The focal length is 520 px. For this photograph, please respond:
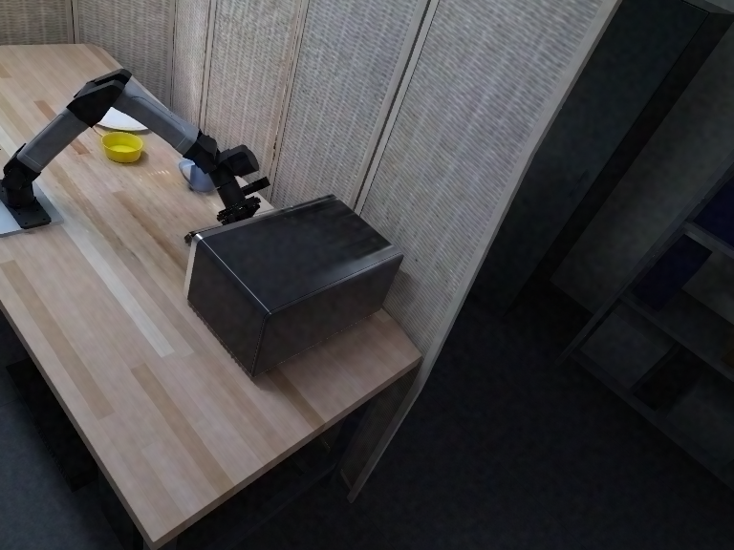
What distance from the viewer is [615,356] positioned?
2508 mm

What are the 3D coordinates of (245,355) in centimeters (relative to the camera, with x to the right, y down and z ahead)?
(-26.0, 17.3, 111.0)

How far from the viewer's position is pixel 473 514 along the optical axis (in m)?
1.923

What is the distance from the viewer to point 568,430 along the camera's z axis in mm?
2363

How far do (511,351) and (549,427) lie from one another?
1.406 ft

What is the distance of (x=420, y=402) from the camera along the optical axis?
223.2cm

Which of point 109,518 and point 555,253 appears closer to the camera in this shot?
point 109,518

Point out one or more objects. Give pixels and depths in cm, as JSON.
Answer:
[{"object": "yellow dish", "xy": [112, 142], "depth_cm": 160.0}, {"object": "black toaster oven", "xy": [251, 272], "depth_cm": 106.7}]

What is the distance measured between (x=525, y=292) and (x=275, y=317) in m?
2.000

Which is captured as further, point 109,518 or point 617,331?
point 617,331

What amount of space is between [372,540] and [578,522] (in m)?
0.859

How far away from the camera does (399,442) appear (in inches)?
80.91

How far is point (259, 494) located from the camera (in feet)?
5.738

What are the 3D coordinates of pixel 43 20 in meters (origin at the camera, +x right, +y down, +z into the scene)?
(-1.207, -0.951, 1.940)

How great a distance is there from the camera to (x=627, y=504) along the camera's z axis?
215.7cm

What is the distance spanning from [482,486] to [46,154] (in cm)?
181.6

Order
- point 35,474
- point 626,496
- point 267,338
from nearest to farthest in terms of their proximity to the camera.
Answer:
point 267,338 < point 35,474 < point 626,496

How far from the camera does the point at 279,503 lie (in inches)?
60.42
